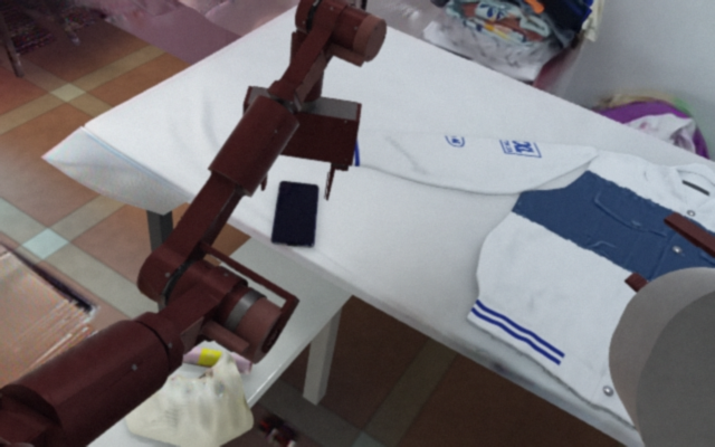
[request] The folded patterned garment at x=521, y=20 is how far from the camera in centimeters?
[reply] 177.0 cm
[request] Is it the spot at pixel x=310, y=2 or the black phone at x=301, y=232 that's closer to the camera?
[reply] The spot at pixel x=310, y=2
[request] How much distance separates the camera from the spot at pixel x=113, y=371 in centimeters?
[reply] 52.0 cm
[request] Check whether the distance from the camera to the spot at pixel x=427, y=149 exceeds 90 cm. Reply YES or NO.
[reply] YES
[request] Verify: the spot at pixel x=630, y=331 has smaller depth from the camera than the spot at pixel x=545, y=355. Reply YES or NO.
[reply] YES
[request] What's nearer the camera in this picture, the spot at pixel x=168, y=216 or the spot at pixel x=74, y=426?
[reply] The spot at pixel x=74, y=426
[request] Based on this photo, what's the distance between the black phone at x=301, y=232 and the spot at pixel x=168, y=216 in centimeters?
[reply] 46.5 cm
